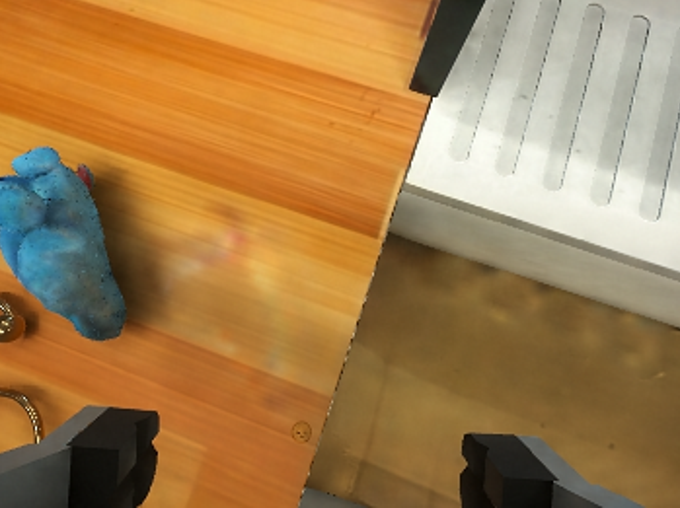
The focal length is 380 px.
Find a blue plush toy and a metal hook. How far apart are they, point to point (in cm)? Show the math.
Blue plush toy: at (49, 218), depth: about 11.8 cm
Metal hook: at (4, 327), depth: about 13.5 cm
Difference in the image plane: about 4.8 cm
Depth difference = 13.5 - 11.8 = 1.7 cm
Distance = sqrt(difference in the image plane^2 + depth difference^2) = sqrt(4.8^2 + 1.7^2) = 5.1 cm
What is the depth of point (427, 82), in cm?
14.9
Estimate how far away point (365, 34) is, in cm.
16.3
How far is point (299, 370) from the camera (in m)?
0.14
